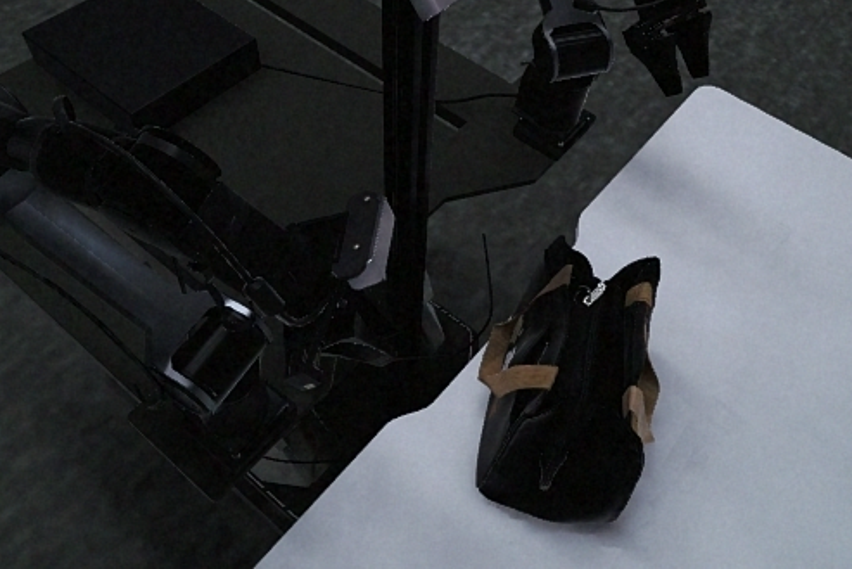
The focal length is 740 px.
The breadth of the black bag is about 20.6 centimeters.
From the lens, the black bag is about 72.6 centimeters away.
